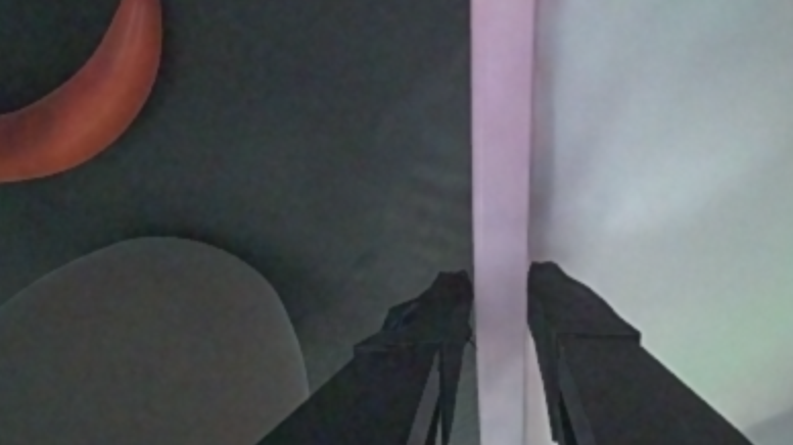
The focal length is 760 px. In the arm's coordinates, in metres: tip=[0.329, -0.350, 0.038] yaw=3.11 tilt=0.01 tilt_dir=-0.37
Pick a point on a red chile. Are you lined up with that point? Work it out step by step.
Red chile: at (7, 143)
Where the gripper would land: (500, 53)
Error right in the image ~ -0.144 m
Error up in the image ~ -0.021 m
Image right, in the arm's axes = (cos(yaw), sin(yaw)) = (cos(3.11), sin(3.11)) = (-1.000, 0.032)
Image up, in the arm's axes = (-sin(yaw), cos(yaw)) = (-0.032, -1.000)
Move = error right * image right + error up * image up = -0.144 * (-1.000, 0.032) + (-0.021) * (-0.032, -1.000) = (0.145, 0.016) m
Target = tip + move = (0.329, -0.350) + (0.145, 0.016) = (0.474, -0.334) m
Length of the move = sqrt(0.145**2 + 0.016**2) = 0.146 m
Lined up (within 0.02 m)? 0.146 >= 0.02, so no
